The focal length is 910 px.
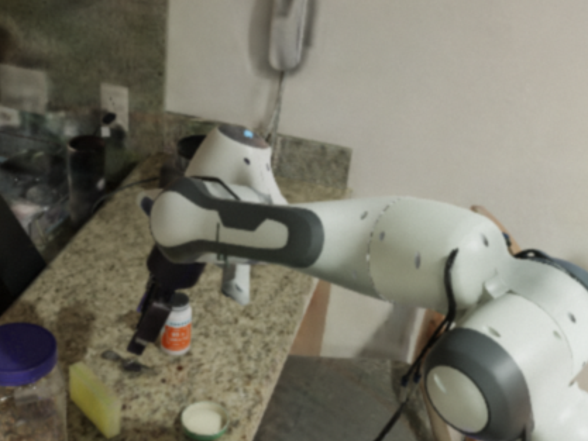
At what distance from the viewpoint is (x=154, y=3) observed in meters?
2.033

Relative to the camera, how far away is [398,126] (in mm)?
2053

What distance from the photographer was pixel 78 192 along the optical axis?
79.50 inches

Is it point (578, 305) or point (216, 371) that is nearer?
point (578, 305)

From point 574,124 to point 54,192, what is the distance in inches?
45.56

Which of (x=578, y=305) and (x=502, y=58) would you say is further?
(x=502, y=58)

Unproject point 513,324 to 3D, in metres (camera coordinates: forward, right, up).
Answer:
(0.805, 0.196, -0.093)

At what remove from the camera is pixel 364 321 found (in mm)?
2338

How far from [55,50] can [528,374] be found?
165.1 cm

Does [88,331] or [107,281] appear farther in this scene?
[107,281]

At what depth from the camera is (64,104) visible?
221.7cm

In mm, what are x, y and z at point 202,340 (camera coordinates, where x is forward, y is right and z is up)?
(1617, -163, -213)

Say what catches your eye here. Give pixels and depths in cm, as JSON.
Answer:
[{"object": "telephone handset", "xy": [288, 14], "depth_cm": 192.0}, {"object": "clear jar", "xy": [4, 429], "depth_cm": 127.7}, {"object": "yellow sponge", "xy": [82, 382], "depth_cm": 140.4}]

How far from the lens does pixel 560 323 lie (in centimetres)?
81.8

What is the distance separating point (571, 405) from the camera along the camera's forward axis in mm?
840

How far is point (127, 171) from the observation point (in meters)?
2.266

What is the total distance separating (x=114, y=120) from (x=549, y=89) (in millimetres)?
1010

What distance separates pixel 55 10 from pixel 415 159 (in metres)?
0.893
